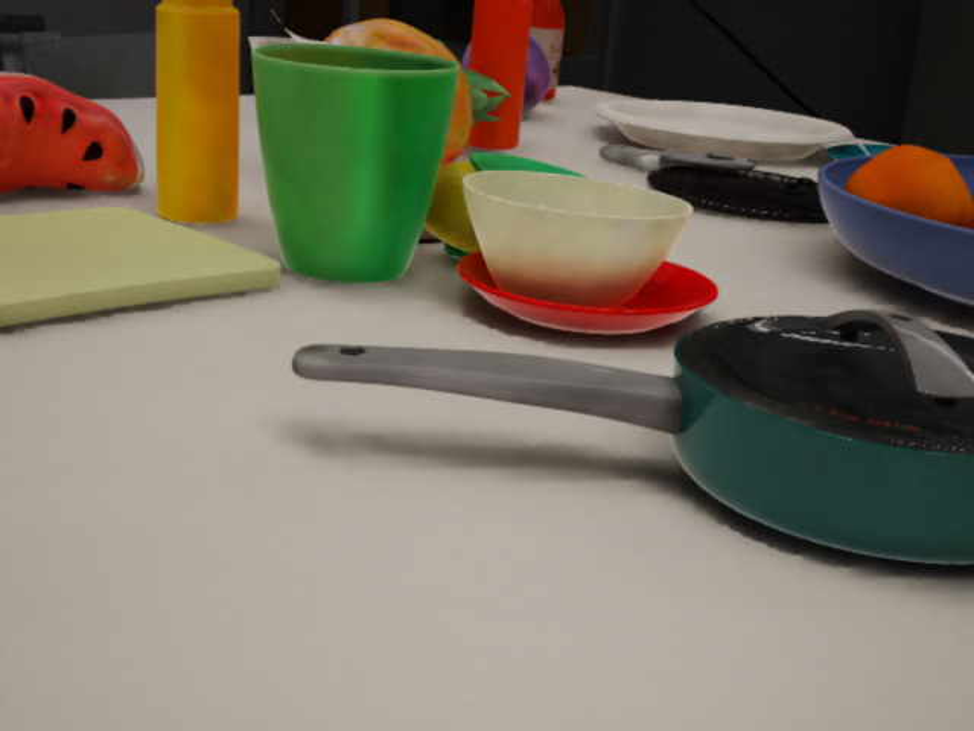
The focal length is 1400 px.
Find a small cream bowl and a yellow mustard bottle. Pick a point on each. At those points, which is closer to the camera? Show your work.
Small cream bowl: pixel (572, 262), depth ≈ 46.5 cm
Yellow mustard bottle: pixel (187, 93), depth ≈ 57.7 cm
Comparison: 46.5 < 57.7
Answer: small cream bowl
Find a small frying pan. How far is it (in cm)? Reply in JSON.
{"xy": [778, 471], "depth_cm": 31.8}
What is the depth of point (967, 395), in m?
0.326
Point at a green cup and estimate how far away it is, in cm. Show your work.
Location: (387, 131)
Edge pixels: (262, 156), (438, 171)
Apparent span = √((438 - 262)² + (171 - 156)²) = 177 px
Physical span ≈ 6.5 cm
Depth = focal length × physical span / apparent span = 1400 × 6.5 / 177 = 51.4 cm
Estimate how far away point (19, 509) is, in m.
0.310
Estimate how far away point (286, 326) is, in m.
0.461
